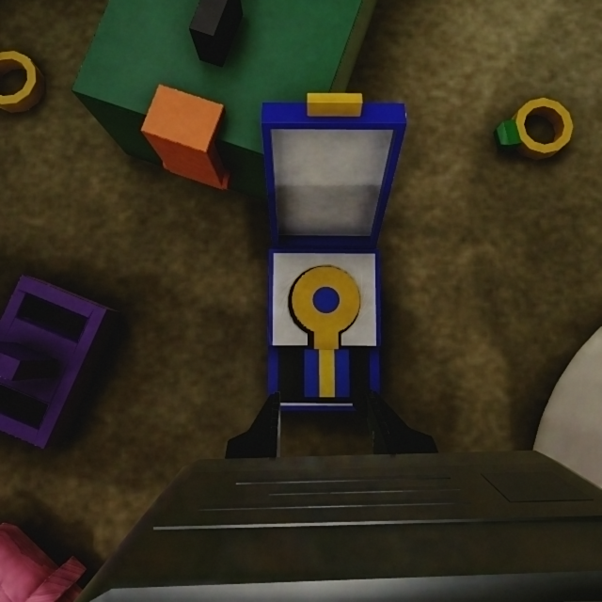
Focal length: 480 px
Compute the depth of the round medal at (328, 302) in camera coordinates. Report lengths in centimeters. 20
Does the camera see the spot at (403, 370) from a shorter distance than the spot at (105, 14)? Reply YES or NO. NO
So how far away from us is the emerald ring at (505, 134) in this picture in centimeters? 22
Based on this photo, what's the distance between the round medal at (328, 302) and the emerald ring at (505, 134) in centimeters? 12
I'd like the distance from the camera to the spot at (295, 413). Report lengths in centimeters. 22
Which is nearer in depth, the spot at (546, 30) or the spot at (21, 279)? spot at (21, 279)
